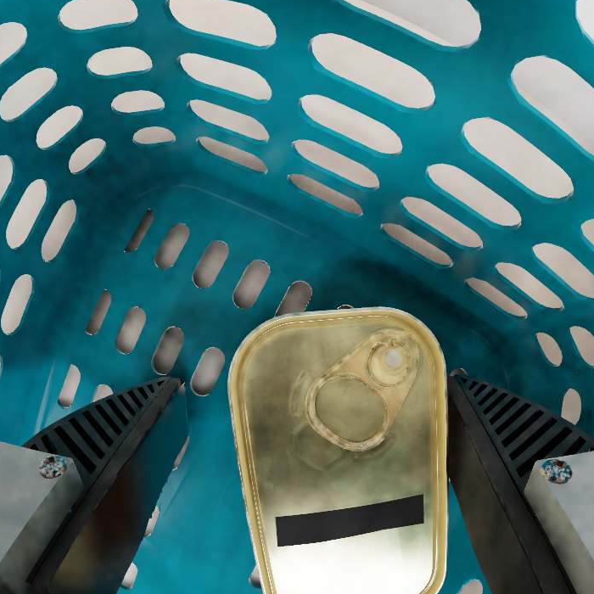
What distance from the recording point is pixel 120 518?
0.233ft

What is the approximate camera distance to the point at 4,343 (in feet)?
0.347

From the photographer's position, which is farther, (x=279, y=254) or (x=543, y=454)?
(x=279, y=254)

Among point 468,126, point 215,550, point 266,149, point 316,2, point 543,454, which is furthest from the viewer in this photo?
point 468,126

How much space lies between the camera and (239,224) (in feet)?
0.466

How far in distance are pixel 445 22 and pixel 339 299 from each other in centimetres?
15.8

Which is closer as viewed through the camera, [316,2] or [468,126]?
[316,2]

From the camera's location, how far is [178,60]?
0.258ft

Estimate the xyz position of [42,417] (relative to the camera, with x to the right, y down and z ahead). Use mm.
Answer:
(-113, 49, 132)

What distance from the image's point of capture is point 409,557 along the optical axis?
0.087m

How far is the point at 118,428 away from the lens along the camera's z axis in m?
0.096

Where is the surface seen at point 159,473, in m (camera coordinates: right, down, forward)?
(-0.043, 0.052, 0.098)

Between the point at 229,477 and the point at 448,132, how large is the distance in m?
0.137

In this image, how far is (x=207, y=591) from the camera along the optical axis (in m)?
0.128

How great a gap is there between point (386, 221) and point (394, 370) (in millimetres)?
47

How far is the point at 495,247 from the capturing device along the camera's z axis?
9.1 cm

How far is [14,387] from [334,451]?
0.413ft

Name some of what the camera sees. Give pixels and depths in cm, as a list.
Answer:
- teal basket (223, 202): 14.2 cm
- rectangular container (352, 523): 8.8 cm
